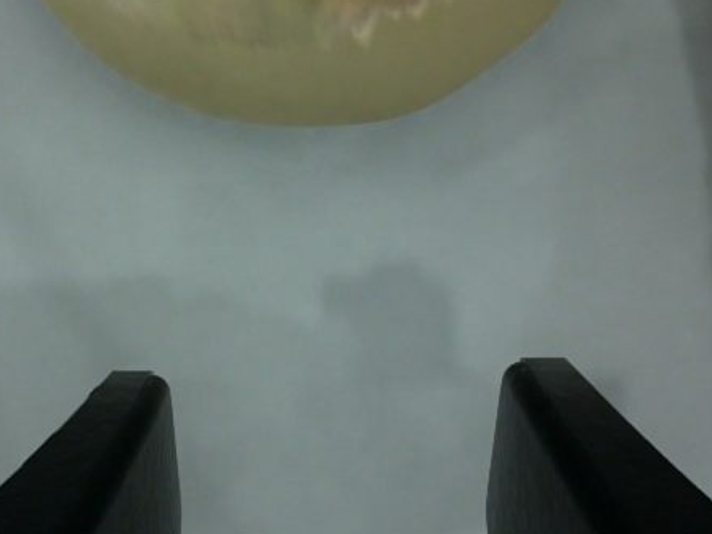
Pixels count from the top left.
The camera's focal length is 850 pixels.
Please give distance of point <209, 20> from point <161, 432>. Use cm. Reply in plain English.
The segment joining point <209, 20> and point <161, 432> has a length of 4.5cm.
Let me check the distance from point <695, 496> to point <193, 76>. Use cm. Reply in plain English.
Point <695, 496> and point <193, 76> sit about 6.9cm from each other.
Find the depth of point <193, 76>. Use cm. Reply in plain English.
Point <193, 76> has a depth from the camera of 10.0cm.
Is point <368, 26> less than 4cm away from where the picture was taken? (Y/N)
N.
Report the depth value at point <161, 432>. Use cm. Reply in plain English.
In this image, the depth of point <161, 432> is roughly 8.0cm.
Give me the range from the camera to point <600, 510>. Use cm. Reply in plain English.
The distance from the camera to point <600, 510> is 6.2cm.
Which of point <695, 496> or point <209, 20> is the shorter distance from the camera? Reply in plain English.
Between point <695, 496> and point <209, 20>, the one that comes first in depth is point <695, 496>.
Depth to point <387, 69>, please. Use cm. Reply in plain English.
The photo places point <387, 69> at a depth of 10.1cm.
